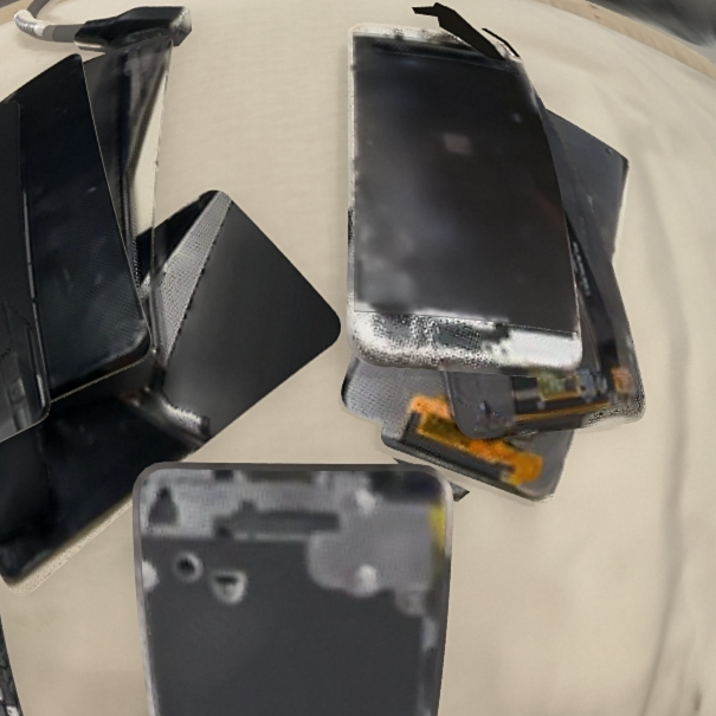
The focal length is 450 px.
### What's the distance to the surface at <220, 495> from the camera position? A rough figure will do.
approx. 0.09 m

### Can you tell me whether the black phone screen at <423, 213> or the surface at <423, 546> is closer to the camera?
the surface at <423, 546>

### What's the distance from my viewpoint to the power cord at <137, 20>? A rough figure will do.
approx. 0.15 m

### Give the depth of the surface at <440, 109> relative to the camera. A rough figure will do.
approx. 0.15 m

